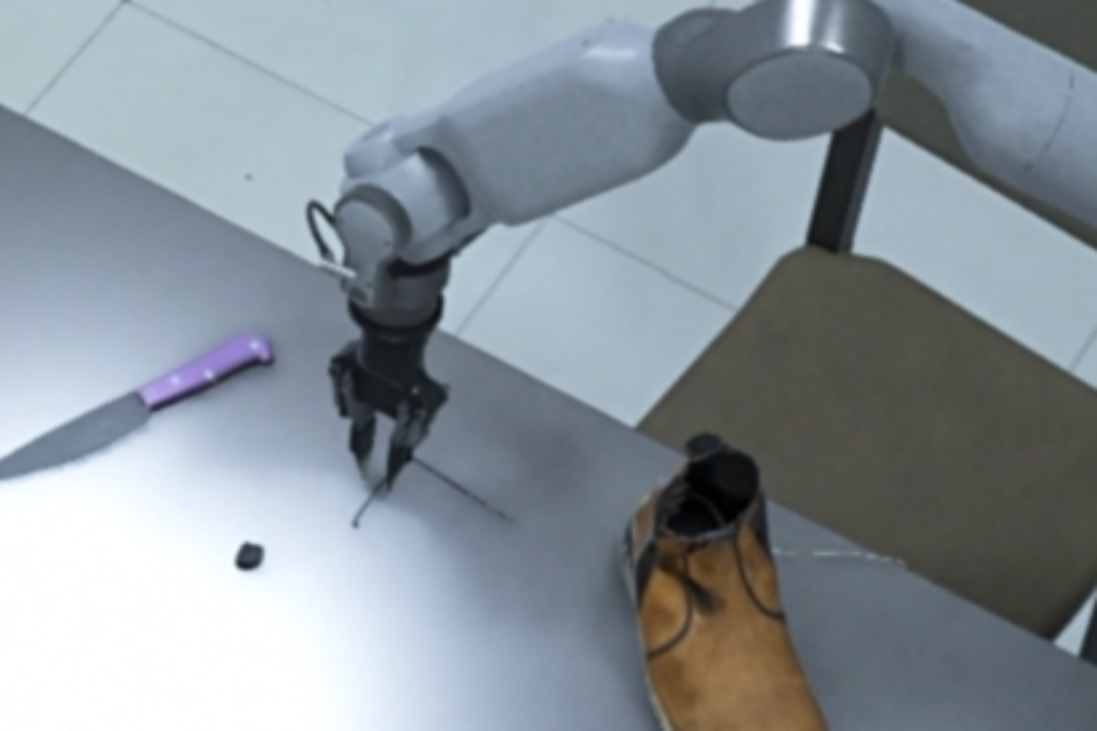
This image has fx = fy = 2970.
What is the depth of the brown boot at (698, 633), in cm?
219.3
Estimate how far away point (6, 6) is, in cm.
358.3
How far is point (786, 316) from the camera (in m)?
2.76
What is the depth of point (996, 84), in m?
1.89
